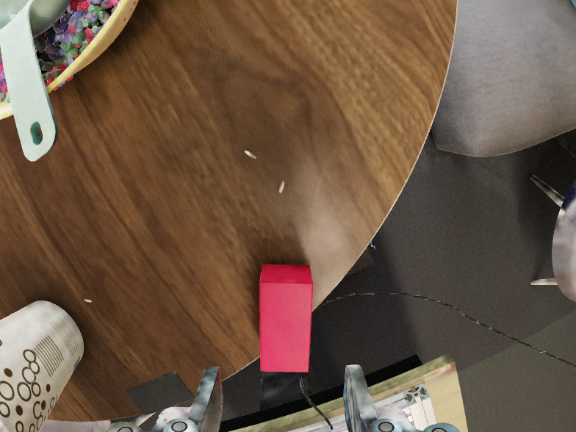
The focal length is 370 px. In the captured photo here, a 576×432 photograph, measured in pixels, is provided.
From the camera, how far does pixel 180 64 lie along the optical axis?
196 mm

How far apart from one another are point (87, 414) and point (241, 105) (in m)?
0.278

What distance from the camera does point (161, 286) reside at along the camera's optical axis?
22.5cm

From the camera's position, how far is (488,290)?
134.9 centimetres

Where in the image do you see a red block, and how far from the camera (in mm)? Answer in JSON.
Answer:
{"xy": [290, 294], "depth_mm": 195}

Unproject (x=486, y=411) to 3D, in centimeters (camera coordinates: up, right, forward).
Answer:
(-99.4, 102.7, 150.8)

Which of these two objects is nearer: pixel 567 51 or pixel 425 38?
pixel 425 38

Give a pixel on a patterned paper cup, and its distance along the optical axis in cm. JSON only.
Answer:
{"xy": [20, 387], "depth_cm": 14.7}

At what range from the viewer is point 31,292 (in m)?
0.226

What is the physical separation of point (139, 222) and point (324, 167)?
117 millimetres

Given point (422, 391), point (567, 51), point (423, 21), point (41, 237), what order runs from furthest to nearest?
point (567, 51)
point (422, 391)
point (41, 237)
point (423, 21)

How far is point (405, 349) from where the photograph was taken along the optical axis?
1.397 metres

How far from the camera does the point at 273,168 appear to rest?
210mm

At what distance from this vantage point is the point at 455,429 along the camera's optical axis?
10.2cm

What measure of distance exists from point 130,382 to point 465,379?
1656mm

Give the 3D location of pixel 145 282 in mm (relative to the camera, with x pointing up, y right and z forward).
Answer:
(-43, -93, 224)

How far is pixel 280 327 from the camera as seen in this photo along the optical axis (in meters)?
0.199

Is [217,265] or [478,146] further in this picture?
[478,146]

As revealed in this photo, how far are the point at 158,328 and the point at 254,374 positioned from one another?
130.8 cm
